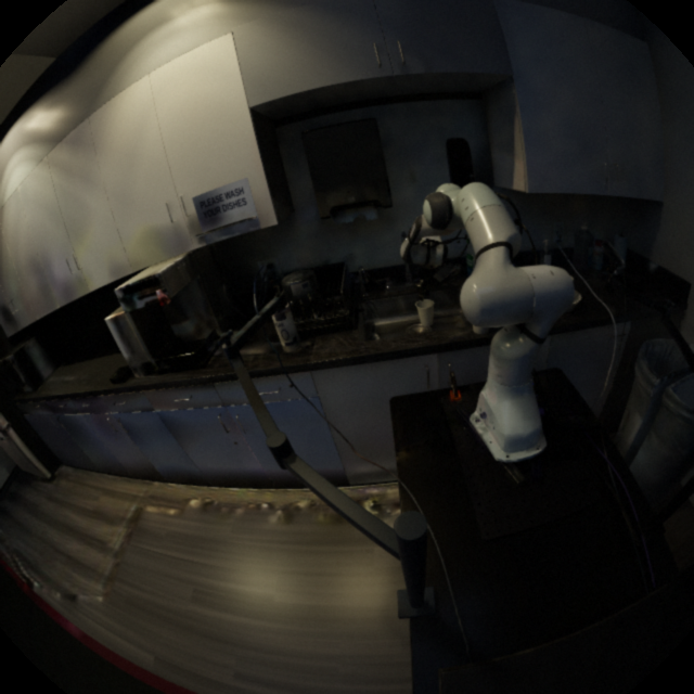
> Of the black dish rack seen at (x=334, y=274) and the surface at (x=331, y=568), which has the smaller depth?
the surface at (x=331, y=568)
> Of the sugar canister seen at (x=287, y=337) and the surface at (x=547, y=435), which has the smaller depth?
the surface at (x=547, y=435)
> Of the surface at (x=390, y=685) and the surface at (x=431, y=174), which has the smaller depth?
the surface at (x=390, y=685)
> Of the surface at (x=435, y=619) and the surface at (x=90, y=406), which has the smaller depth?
the surface at (x=435, y=619)
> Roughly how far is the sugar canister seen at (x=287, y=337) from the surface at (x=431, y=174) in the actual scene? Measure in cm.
100.2 centimetres
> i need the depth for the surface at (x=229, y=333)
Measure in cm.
57.7 centimetres
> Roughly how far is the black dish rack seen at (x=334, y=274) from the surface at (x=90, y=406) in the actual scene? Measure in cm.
163.1 centimetres
